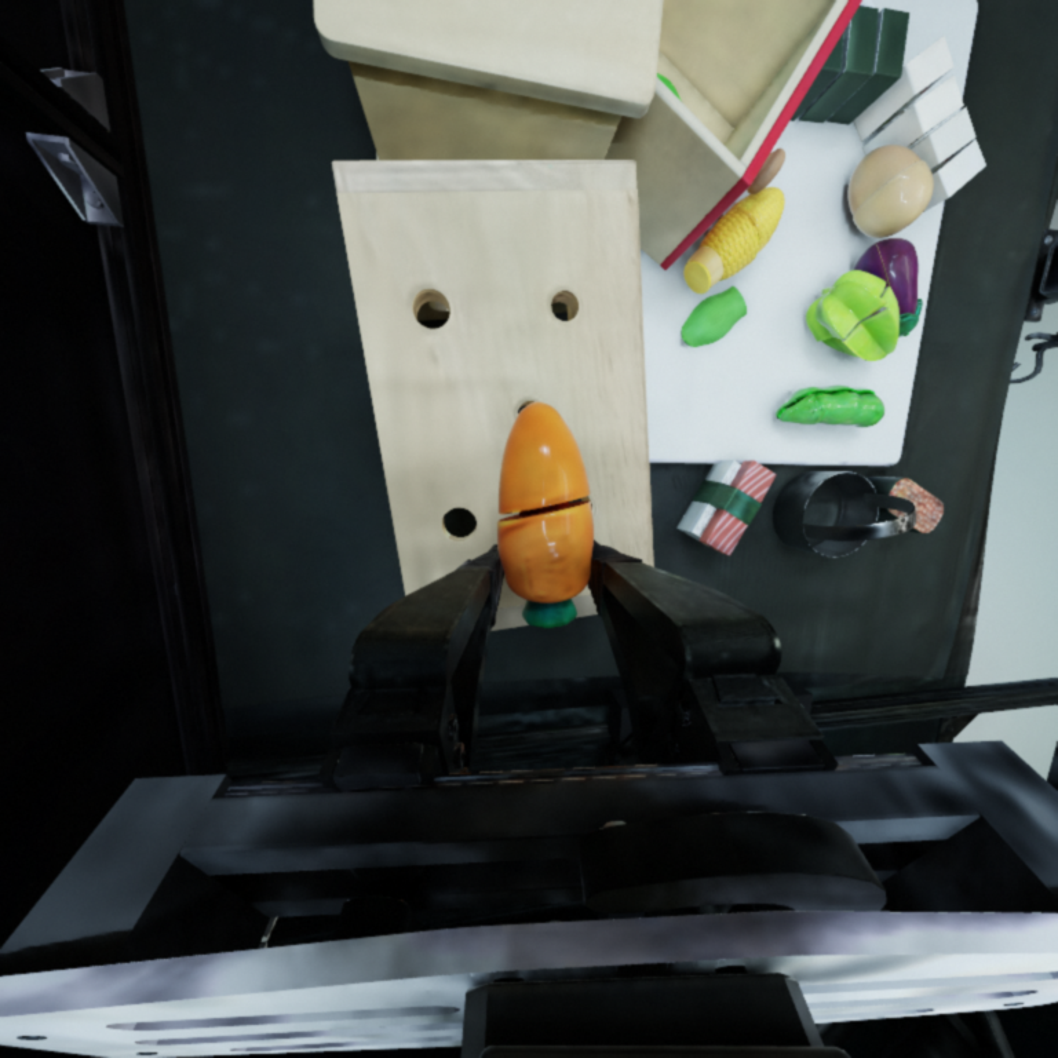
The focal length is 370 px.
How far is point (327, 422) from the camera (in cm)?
27.7
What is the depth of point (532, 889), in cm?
6.7
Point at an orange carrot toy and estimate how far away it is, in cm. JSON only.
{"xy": [557, 571], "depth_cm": 12.0}
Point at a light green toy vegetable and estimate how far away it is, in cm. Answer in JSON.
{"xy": [854, 305], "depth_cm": 27.6}
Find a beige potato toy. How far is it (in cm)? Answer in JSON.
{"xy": [918, 186], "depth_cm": 25.9}
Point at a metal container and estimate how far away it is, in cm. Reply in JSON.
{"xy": [835, 537], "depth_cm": 29.0}
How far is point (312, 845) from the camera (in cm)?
5.4
